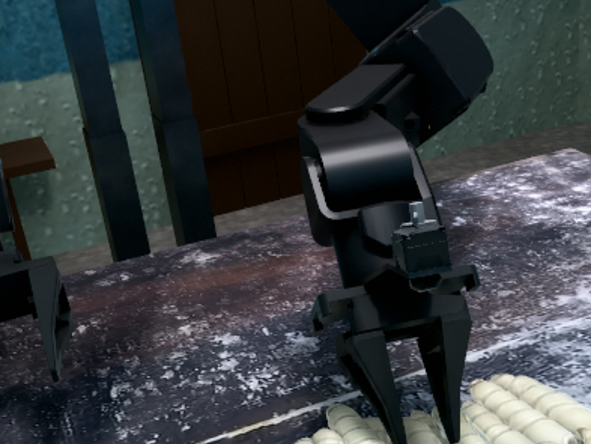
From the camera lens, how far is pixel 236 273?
833mm

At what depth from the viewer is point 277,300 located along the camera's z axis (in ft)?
2.514

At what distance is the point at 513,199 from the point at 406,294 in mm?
478

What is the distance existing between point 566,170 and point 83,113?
0.614 meters

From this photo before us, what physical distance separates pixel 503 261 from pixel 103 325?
385 millimetres

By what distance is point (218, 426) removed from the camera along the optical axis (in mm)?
591

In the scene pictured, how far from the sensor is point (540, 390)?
1.798 feet

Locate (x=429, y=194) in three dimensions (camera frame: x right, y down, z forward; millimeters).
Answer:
(85, -17, 517)

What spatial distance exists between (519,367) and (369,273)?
0.606ft

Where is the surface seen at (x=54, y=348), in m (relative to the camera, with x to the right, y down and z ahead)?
(-0.165, 0.087, 0.567)

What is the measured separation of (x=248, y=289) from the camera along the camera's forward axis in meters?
0.795

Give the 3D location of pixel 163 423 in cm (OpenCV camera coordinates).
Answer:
(-9.8, 14.9, 60.4)

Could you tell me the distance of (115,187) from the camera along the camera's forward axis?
107.8cm

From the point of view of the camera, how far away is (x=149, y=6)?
102.7 cm

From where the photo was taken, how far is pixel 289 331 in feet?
2.322

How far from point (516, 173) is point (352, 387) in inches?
19.21

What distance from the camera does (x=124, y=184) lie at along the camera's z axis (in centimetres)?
108.1

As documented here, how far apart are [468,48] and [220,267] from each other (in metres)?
0.330
